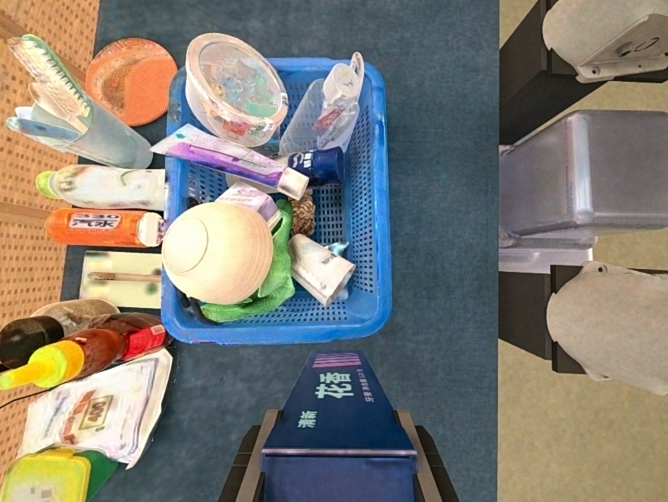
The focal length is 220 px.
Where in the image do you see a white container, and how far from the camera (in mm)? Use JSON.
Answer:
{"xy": [317, 278], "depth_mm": 285}

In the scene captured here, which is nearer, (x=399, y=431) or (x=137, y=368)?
(x=399, y=431)

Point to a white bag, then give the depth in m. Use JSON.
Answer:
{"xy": [101, 409], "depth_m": 0.321}

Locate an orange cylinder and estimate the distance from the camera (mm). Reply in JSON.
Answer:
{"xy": [128, 234], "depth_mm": 317}

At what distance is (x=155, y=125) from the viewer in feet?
1.252

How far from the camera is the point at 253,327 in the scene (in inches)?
10.35

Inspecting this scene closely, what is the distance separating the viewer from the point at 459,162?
0.376 m

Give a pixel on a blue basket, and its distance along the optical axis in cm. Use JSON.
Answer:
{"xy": [370, 315], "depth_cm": 26.8}

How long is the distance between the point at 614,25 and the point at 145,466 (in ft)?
3.194

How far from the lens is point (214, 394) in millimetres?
359

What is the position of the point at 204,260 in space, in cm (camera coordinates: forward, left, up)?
(20.1, 11.6, -0.7)

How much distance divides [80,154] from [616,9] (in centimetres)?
77.7

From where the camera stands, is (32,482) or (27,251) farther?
(27,251)

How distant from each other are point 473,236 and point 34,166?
128.0 centimetres

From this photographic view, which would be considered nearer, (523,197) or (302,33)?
(302,33)

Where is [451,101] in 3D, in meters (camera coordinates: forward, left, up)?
(0.382, -0.207, 0.263)

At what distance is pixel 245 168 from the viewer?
26.4cm

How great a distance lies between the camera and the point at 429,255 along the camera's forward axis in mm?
368

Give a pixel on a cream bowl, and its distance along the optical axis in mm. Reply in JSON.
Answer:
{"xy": [205, 265], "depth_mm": 202}

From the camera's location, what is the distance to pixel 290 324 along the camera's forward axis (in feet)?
0.878

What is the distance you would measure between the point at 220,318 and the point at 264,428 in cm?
21.3

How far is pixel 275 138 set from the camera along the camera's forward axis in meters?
0.311
